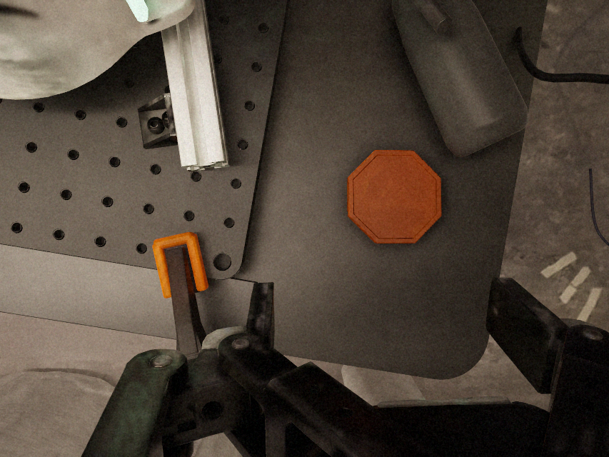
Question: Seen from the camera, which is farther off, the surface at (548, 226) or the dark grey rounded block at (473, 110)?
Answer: The surface at (548, 226).

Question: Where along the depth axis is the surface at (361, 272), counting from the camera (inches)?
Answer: 12.0 in.

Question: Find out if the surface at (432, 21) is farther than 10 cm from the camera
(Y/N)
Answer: Y.

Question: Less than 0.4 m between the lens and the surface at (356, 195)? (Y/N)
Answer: Y.

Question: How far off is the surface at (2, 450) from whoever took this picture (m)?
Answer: 0.748 m.

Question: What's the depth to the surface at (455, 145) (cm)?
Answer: 27.7 cm.

